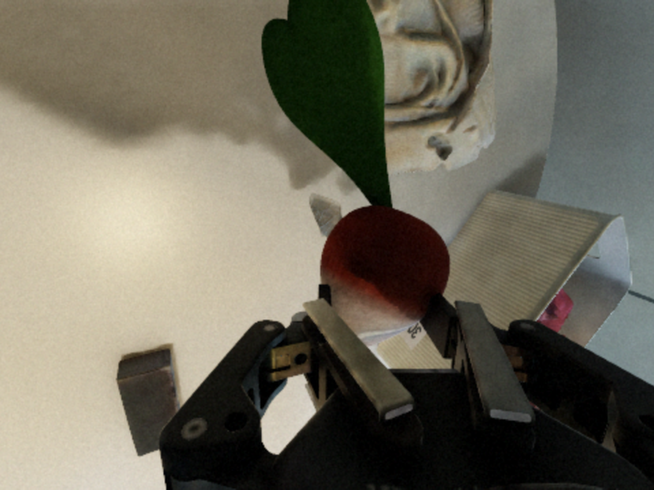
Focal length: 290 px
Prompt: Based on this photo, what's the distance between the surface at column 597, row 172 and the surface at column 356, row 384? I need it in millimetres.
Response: about 871 mm

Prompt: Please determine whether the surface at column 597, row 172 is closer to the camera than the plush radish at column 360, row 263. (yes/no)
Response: no

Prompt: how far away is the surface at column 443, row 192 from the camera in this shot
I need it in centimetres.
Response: about 44 cm

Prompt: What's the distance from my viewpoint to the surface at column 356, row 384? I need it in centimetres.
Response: about 8 cm

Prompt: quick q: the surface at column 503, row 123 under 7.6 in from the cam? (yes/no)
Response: no

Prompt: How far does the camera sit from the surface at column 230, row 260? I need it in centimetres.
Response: about 32 cm

